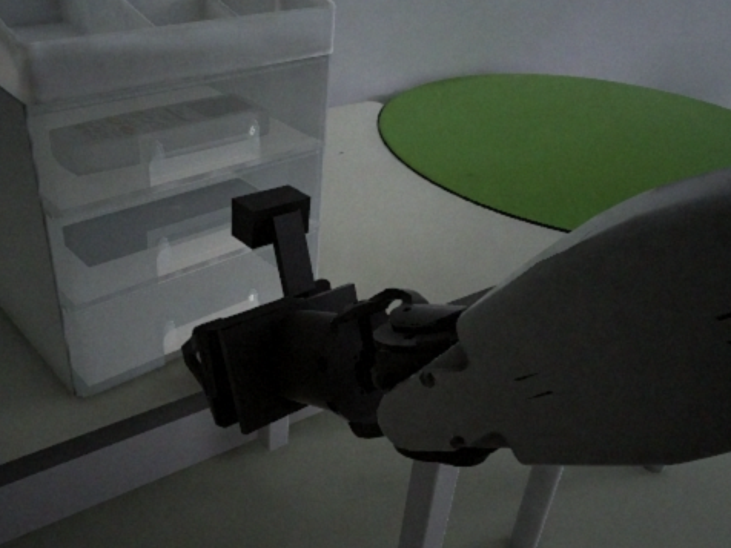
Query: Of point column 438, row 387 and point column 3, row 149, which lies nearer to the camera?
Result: Point column 438, row 387, it seems.
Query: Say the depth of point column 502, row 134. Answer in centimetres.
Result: It's about 98.1 centimeters away.
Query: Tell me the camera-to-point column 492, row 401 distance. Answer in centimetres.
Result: Maybe 29.4 centimeters.
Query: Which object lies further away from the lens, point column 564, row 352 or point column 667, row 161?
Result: Point column 667, row 161 is further away.
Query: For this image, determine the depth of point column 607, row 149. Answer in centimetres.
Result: Around 96.2 centimeters.
